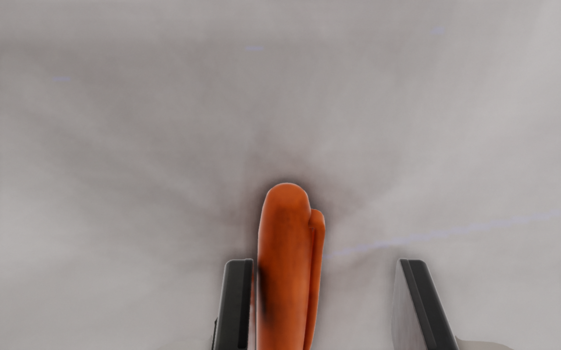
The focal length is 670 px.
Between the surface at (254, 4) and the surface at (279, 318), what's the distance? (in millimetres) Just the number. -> 73
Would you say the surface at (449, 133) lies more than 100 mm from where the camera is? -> Yes
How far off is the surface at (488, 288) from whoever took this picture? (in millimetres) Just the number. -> 170
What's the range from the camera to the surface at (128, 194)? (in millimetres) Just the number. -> 148
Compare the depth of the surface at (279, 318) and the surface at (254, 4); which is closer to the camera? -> surface at (254, 4)
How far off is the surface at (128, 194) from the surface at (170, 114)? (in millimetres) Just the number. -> 24
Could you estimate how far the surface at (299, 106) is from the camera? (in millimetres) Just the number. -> 135
